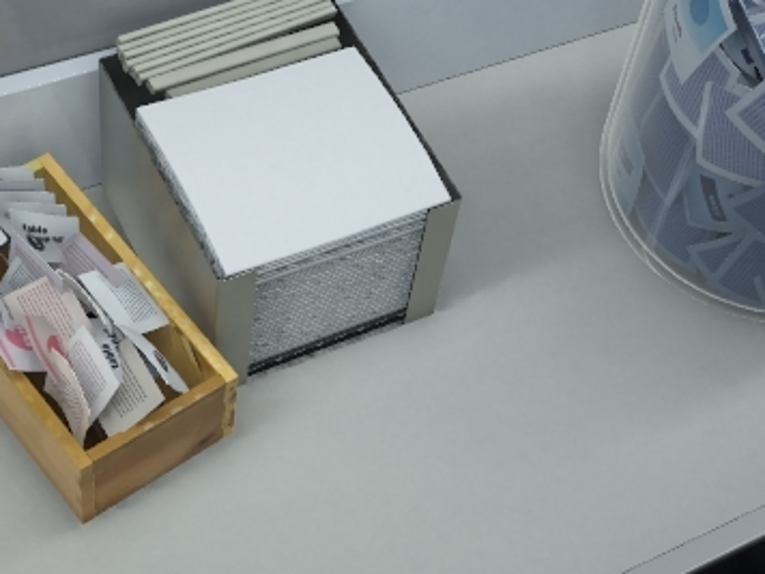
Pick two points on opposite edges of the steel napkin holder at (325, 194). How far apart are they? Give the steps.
True size ≈ 20.8 cm
Edges: (170, 19), (367, 333)
Apparent size = √((367 - 170)² + (333 - 19)²) = 371 px
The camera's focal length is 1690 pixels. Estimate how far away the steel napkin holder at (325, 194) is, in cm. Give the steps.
Distance = focal length · true size / apparent size = 1690 · 20.8 / 371 = 94.7 cm
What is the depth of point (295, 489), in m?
0.911
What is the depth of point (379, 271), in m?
0.935
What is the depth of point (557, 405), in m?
0.977
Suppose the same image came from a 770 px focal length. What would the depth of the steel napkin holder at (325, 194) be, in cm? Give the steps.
Distance = focal length · true size / apparent size = 770 · 20.8 / 371 = 43.2 cm
